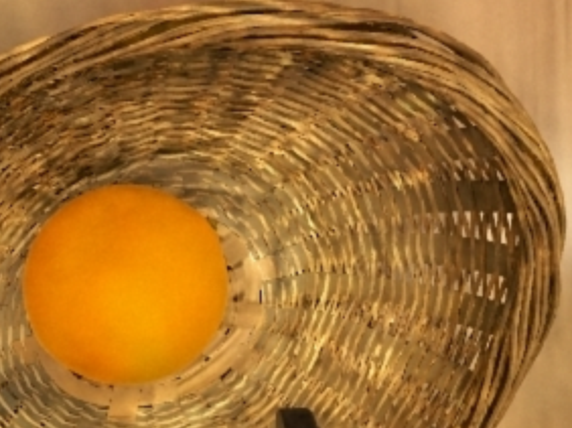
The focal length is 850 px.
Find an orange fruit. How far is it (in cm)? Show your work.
Position in the image: (130, 319)
Edges: (22, 284), (229, 284)
Apparent size = 229 - 22 = 207 px
Physical size ~ 5.6 cm
Distance = focal length * physical size / apparent size = 850 * 5.6 / 207 = 23.0 cm
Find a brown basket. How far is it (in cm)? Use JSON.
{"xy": [538, 218], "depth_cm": 18.5}
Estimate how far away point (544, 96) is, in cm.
25.0
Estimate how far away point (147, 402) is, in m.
0.291
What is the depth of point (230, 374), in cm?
28.3
